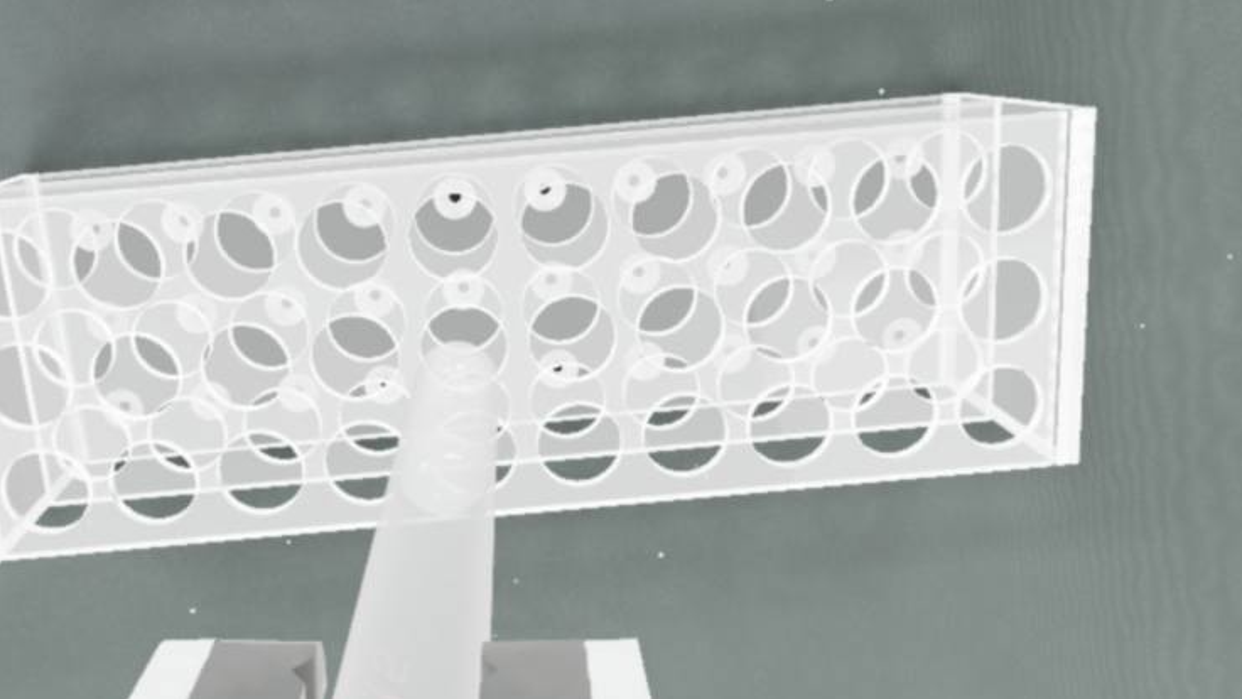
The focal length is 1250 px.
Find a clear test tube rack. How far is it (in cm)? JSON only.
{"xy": [220, 358], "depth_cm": 30.8}
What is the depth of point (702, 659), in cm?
37.9
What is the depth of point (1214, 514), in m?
0.37
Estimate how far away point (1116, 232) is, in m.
0.35
